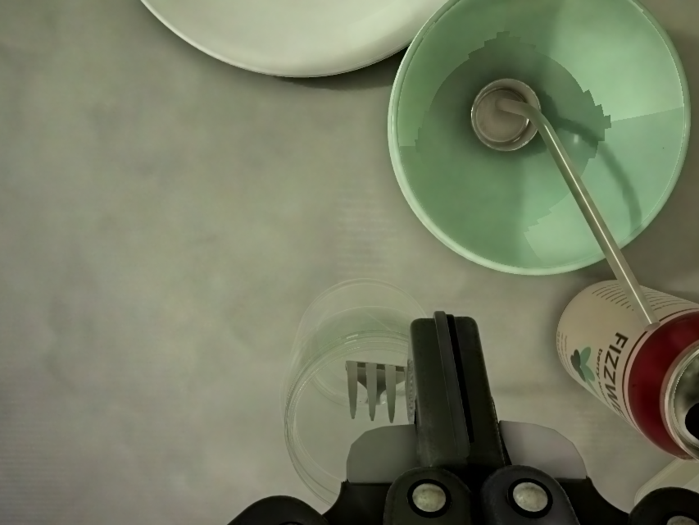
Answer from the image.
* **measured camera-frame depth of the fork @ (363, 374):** 0.226 m.
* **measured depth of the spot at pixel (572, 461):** 0.094 m.
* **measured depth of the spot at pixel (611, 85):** 0.321 m.
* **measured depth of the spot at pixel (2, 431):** 0.367 m.
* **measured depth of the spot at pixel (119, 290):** 0.358 m.
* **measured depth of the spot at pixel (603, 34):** 0.307 m.
